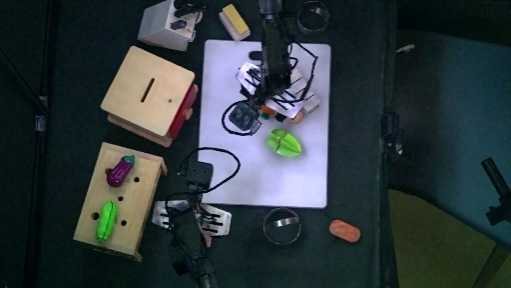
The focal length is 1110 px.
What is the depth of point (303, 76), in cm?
240.6
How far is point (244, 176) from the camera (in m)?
2.356
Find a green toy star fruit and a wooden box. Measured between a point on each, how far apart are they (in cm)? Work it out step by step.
Green toy star fruit: pixel (269, 141), depth ~ 234.4 cm
Wooden box: pixel (148, 111), depth ~ 228.6 cm
Offset across the image ~ 25.9 cm
Depth offset = 234.4 - 228.6 = 5.8 cm
Distance = sqrt(offset across the image**2 + depth offset**2) = sqrt(25.9**2 + 5.8**2) = 26.5 cm
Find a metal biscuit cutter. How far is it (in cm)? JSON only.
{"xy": [293, 220], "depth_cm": 226.9}
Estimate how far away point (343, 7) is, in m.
2.451
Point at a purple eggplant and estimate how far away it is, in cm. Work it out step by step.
Position in the image: (122, 173)
Opposite edges: (110, 185), (131, 155)
Span in the image = sqrt((131 - 110)**2 + (185 - 155)**2) = 37 px
Real span ~ 7.5 cm
Distance from the camera = focal length * real span / span in the image = 1110 * 7.5 / 37 = 225.0 cm
